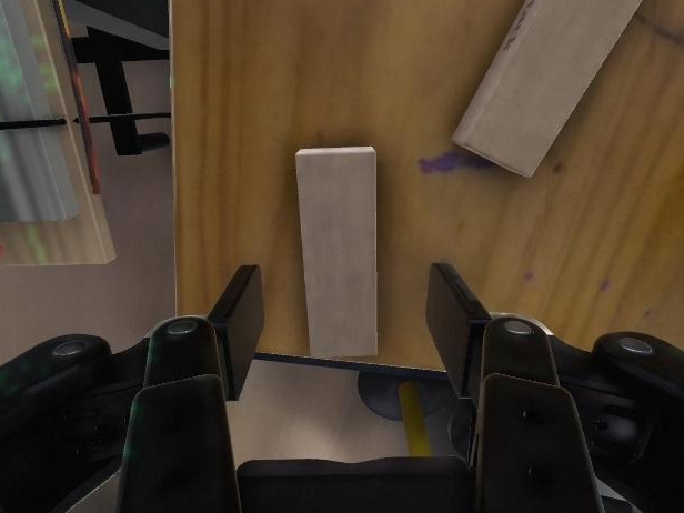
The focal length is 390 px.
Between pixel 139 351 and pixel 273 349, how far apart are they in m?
0.09

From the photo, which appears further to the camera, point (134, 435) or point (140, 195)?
point (140, 195)

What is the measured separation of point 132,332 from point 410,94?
1.42 meters

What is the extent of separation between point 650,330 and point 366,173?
13.7 centimetres

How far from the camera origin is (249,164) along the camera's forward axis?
0.13 meters

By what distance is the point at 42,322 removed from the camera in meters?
1.29

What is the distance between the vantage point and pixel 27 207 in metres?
0.37

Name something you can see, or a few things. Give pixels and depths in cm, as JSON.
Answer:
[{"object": "wooden block", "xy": [332, 171], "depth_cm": 12.0}]

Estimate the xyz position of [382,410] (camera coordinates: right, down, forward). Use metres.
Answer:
(0.144, 0.547, 1.371)

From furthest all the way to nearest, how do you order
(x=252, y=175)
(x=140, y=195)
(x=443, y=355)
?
(x=140, y=195) > (x=252, y=175) > (x=443, y=355)

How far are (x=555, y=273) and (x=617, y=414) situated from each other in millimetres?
90

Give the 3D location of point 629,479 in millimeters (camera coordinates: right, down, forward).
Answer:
(52, 40, 70)

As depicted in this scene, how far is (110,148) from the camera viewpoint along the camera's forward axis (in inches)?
42.90

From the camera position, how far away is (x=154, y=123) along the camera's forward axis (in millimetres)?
1066

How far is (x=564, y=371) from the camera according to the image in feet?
0.24

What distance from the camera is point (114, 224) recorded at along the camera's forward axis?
1.17 metres

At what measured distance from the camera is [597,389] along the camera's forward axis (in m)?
0.07

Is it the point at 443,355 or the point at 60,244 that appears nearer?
the point at 443,355
